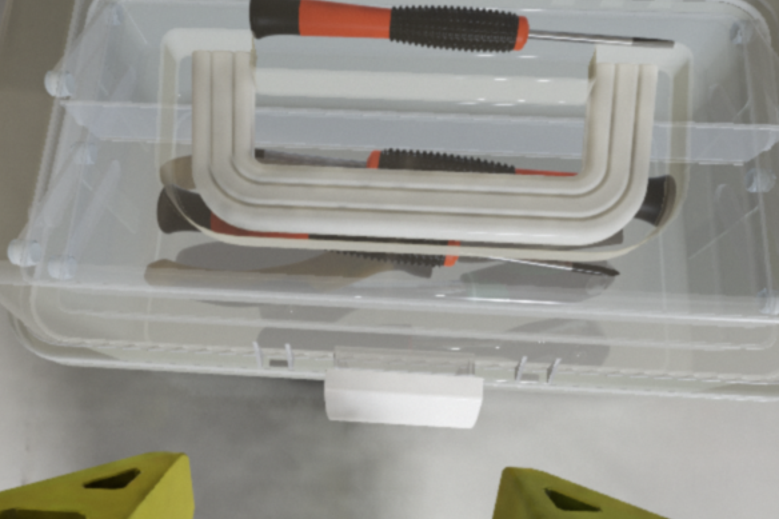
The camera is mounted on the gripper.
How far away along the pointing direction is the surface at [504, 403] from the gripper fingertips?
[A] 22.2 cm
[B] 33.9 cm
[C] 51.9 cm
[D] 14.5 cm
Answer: D
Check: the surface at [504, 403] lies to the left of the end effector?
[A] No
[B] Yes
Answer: A
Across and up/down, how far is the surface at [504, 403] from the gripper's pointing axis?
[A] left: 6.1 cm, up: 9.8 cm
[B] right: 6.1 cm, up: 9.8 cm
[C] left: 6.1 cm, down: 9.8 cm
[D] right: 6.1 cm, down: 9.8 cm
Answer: D
